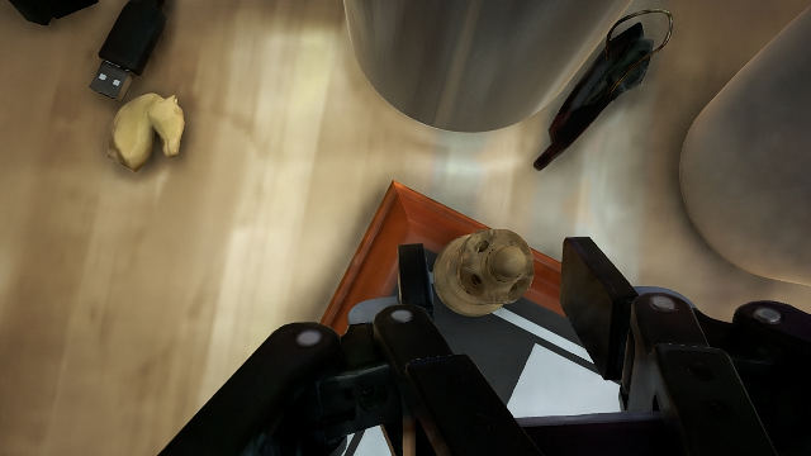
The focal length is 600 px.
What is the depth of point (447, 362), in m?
0.10
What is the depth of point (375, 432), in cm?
20.2
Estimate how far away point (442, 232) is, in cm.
21.2
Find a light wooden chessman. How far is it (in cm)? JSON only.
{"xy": [492, 278], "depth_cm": 15.4}
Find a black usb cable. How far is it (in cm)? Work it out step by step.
Location: (115, 90)
Edge pixels: (105, 95), (119, 67)
Apparent span = sqrt((119 - 105)^2 + (95 - 67)^2) = 31 px
Actual span ≈ 1.2 cm
Depth = focal length * actual span / apparent span = 600 * 1.2 / 31 = 23.2 cm
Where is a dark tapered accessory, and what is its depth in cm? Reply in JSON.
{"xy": [578, 112], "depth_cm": 23.5}
